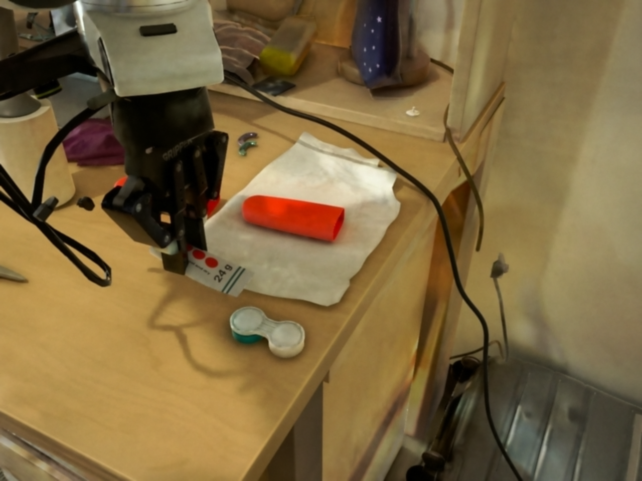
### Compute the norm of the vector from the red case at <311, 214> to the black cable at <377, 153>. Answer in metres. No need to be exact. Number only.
0.12

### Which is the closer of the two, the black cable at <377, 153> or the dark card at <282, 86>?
black cable

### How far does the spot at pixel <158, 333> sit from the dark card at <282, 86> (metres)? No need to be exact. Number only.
0.49

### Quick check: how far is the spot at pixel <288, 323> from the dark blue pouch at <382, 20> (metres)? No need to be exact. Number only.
0.47

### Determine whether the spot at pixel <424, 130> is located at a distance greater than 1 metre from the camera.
No

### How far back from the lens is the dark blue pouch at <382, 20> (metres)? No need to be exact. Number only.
0.79

